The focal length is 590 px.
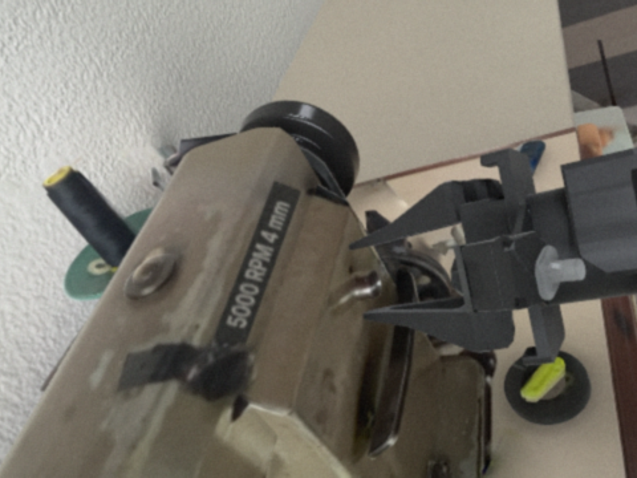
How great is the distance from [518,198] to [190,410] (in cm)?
17.0

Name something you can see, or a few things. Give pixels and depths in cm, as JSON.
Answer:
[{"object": "small yellow green clip", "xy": [536, 383], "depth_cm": 38.2}, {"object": "black thread cone", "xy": [61, 183], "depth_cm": 55.3}]

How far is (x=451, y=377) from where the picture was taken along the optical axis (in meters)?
0.433

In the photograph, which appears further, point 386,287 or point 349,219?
point 386,287

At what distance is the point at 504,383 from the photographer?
39.9cm

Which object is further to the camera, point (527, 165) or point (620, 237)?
point (527, 165)

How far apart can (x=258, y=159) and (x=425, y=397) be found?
208 mm

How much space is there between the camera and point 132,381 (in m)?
0.225

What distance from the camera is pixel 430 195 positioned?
0.940ft

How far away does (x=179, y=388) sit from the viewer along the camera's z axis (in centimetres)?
22.7

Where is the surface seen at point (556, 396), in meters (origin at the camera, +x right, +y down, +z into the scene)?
(0.154, 0.102, 0.375)

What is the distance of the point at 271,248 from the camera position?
29.9 centimetres

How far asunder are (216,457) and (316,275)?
110 mm

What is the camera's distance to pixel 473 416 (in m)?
0.402

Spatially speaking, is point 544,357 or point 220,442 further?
point 544,357

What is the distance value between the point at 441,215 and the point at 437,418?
0.630 feet

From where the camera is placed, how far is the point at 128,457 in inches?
8.05

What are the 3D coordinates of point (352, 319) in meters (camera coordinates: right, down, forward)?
(0.019, 0.046, 0.332)
